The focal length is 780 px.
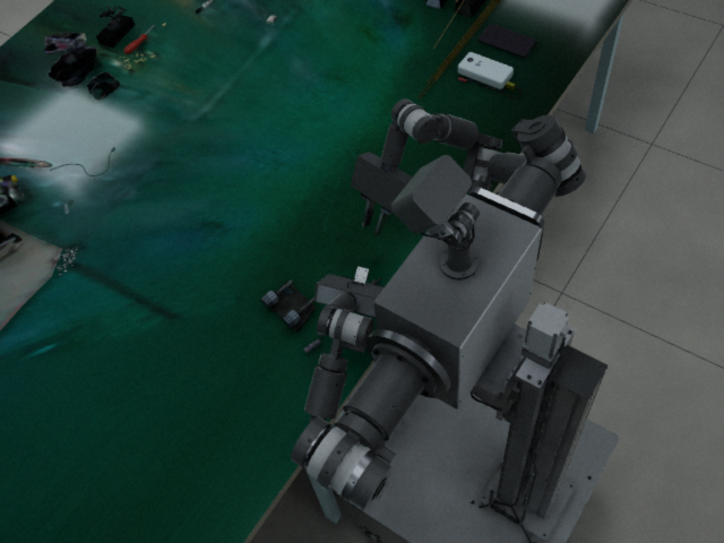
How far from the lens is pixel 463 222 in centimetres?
124.1

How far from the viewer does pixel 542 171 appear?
4.981 feet

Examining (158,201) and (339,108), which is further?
(339,108)

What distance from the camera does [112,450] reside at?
5.653 ft

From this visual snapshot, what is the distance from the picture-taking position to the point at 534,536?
1.950 metres

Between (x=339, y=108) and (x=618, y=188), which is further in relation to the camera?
(x=618, y=188)

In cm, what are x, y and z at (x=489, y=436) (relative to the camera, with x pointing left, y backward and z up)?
(-34.6, -210.6, -44.7)

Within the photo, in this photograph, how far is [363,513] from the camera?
202.5cm

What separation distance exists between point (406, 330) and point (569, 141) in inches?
22.10

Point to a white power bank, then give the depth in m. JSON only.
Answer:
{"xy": [470, 65], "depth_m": 2.266}

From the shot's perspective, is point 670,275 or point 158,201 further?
point 670,275

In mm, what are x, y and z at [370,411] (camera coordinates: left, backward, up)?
(-14, -1268, -229)

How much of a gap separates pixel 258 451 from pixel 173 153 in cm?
95.2

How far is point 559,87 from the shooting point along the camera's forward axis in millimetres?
2229

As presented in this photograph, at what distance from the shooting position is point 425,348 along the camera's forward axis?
1.331 meters

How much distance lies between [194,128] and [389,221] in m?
0.679

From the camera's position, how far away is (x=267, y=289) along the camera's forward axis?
1.928 metres

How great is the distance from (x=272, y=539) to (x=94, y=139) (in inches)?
50.96
